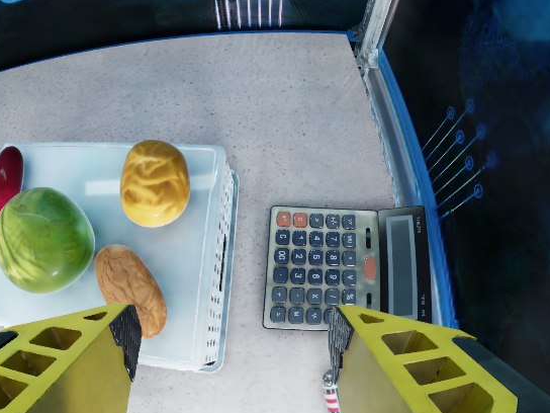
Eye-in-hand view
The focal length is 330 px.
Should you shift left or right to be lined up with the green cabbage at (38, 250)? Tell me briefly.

Left.

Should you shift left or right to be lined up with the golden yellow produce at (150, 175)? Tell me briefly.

Left.

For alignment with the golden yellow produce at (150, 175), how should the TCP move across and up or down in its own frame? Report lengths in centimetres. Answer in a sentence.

To line the gripper up with the golden yellow produce at (150, 175) in its own frame, it should move 8.0 centimeters to the left and 3.2 centimeters down.

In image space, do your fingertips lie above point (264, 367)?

Yes.

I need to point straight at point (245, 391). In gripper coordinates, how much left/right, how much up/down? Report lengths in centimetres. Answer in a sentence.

The in-plane displacement from the gripper axis to point (245, 391) amounts to 0.1 centimeters to the right and 26.5 centimeters down.

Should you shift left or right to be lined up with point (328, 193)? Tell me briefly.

Right.

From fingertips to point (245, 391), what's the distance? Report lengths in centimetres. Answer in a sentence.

The gap is 29.8 centimeters.

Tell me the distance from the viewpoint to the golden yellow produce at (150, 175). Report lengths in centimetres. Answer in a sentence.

The golden yellow produce at (150, 175) sits about 27.7 centimeters away.

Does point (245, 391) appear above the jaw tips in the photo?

No.

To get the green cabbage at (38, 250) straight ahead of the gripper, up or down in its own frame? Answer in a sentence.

To aim directly at the green cabbage at (38, 250), the end effector must shift, in its own frame, down.

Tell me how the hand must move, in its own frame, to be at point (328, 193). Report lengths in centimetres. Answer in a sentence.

Using the gripper's own axes, the move from the fingertips to point (328, 193) is 10.6 centimeters to the right, 10.8 centimeters down and 31.4 centimeters forward.

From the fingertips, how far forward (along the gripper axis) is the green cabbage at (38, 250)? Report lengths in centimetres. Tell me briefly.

Around 12.3 centimeters to go.

